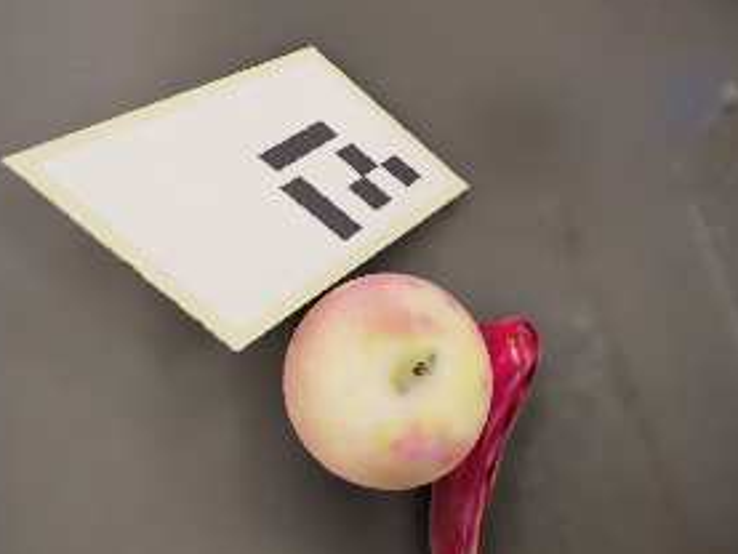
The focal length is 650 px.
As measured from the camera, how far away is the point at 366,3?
319 mm

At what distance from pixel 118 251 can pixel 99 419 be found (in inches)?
3.88

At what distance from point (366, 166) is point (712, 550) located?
25.0 centimetres

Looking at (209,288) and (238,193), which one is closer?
(209,288)

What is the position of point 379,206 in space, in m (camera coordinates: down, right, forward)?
(-0.031, 0.006, 0.283)

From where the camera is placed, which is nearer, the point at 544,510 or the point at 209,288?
the point at 209,288

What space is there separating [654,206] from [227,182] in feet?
0.705

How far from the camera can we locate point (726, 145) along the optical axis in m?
0.338

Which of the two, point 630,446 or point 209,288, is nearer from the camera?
point 209,288

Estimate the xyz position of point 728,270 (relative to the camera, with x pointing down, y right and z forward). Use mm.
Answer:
(-4, 187, 331)

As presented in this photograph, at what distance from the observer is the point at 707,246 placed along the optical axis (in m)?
0.331

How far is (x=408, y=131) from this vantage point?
31.6 cm

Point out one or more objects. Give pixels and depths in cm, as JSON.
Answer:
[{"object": "white card", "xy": [217, 214], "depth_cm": 24.6}, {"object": "round pale fruit", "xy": [395, 414], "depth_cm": 22.9}]

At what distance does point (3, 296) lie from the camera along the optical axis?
0.936 feet

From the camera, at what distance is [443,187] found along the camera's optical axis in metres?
0.306

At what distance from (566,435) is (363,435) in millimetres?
129

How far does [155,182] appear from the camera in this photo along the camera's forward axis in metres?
0.240

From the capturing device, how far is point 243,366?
0.296 metres
